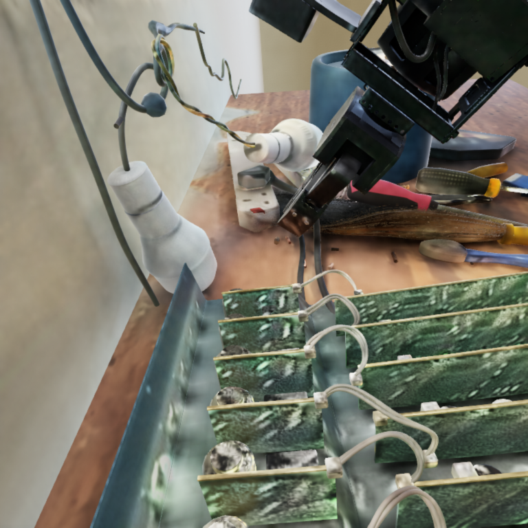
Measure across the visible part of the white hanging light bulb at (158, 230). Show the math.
True span ≈ 12.4 cm
Edge pixels: (110, 174), (207, 287)
Span in the image = √((207 − 110)² + (287 − 174)²) = 149 px
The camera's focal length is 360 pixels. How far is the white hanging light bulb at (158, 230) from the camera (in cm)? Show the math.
Depth = focal length × true span ÷ span in the image = 360 × 12.4 ÷ 149 = 30.0 cm
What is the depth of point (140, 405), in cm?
17.9
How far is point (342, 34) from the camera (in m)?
1.937
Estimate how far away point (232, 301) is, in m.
0.262
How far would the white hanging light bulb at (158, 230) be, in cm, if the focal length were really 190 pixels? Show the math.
Depth = focal length × true span ÷ span in the image = 190 × 12.4 ÷ 149 = 15.8 cm
